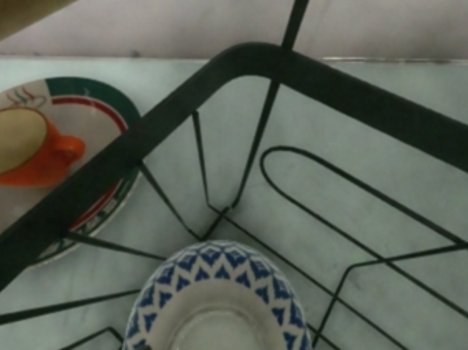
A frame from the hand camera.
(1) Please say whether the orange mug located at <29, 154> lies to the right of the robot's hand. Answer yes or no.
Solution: No.
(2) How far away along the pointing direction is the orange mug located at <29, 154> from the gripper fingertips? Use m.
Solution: 0.136 m.
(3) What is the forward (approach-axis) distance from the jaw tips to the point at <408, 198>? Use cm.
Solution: 13.0 cm.
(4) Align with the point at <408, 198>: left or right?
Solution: Right.
